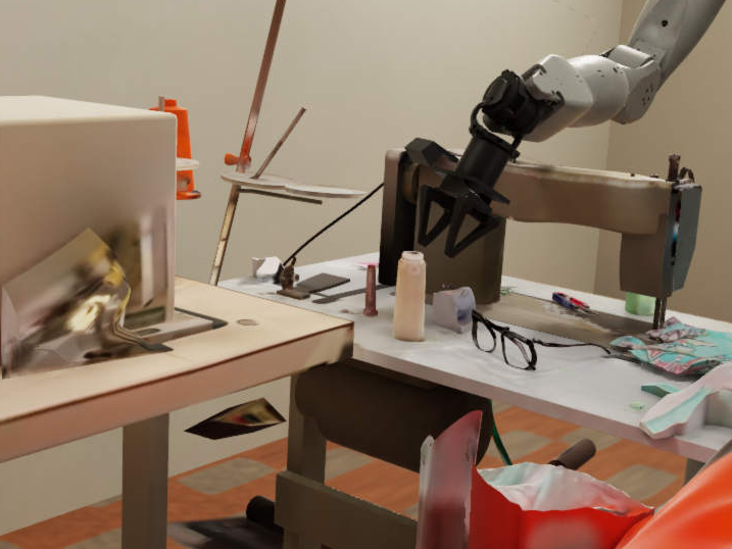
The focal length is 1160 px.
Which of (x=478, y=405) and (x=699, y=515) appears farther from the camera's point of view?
(x=478, y=405)

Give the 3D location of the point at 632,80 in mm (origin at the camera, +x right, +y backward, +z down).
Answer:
(411, -1786, -300)

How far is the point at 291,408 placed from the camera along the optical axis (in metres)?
1.900

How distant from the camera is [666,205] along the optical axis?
151.4 centimetres

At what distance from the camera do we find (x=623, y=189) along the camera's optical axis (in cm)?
154.3

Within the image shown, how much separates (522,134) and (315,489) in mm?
683

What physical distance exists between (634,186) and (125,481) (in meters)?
0.817

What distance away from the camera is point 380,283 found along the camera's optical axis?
6.002 ft

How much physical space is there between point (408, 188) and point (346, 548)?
576 millimetres

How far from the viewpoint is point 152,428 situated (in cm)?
159.4

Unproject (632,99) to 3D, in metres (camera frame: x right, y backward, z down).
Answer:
(0.417, -1.811, -0.274)

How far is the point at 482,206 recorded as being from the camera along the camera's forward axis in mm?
1475

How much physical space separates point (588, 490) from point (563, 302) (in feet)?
1.939

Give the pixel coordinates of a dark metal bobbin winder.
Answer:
(302, 292)

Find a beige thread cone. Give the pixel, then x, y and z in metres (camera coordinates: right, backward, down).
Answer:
[413, 260], at (0.062, -1.498, -0.018)

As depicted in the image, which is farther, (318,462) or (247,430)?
(318,462)

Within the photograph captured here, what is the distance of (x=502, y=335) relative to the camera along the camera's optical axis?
143.4 cm

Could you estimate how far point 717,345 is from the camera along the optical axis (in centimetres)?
148.8

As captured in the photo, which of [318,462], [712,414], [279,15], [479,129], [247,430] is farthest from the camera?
[318,462]
